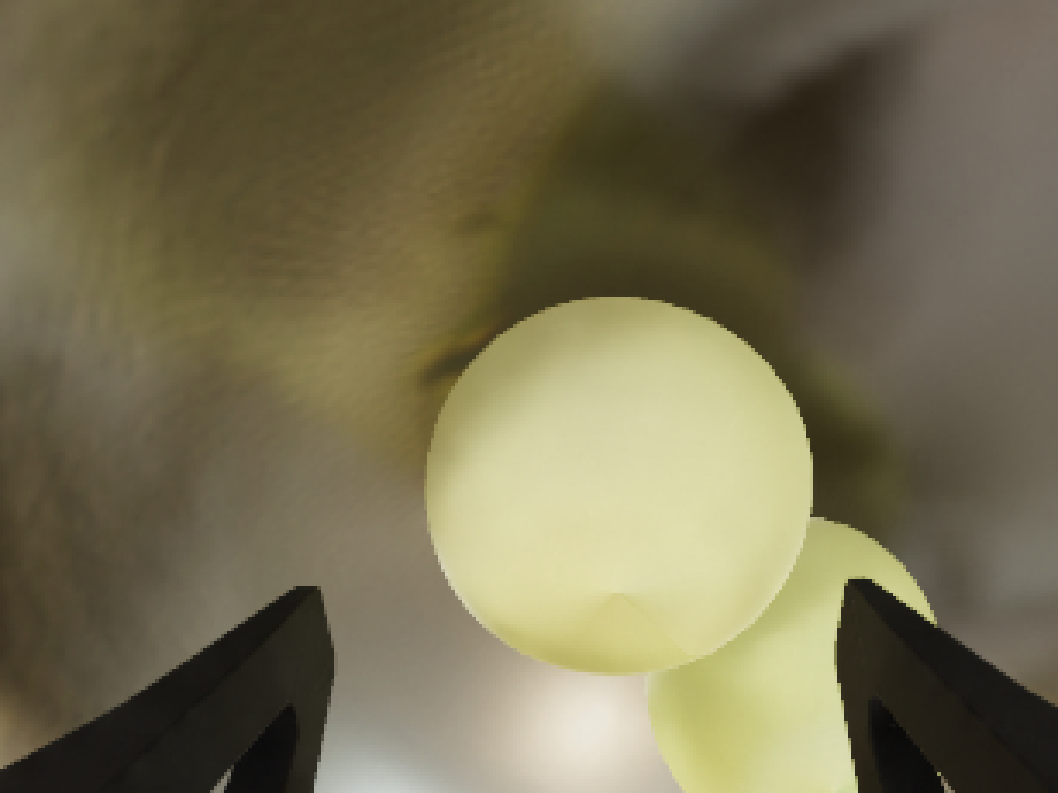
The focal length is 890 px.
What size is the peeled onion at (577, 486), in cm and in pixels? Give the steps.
Real span ≈ 5.3 cm
Endpoints: (427, 486), (812, 486)
Apparent span = 812 - 427 = 385 px
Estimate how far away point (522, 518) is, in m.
0.111
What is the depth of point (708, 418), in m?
0.112
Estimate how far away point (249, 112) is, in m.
0.092
